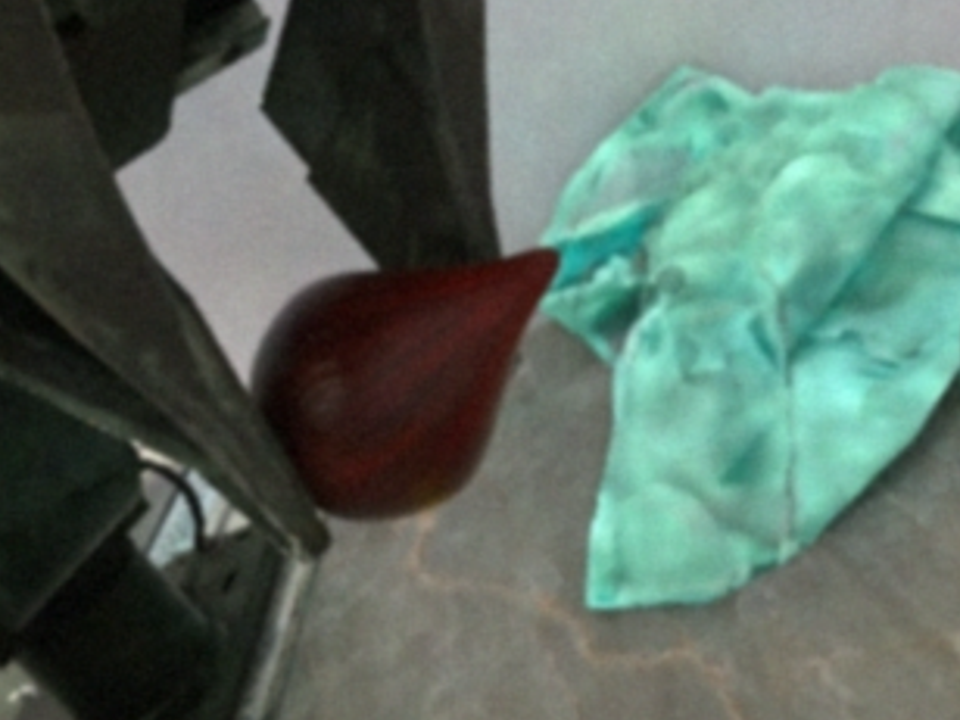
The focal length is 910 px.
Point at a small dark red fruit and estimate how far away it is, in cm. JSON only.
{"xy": [403, 431], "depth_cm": 15.3}
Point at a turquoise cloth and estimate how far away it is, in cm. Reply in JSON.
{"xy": [836, 297], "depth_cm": 34.7}
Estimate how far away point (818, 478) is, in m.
0.312
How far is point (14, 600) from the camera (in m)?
0.296
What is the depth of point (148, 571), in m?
0.359
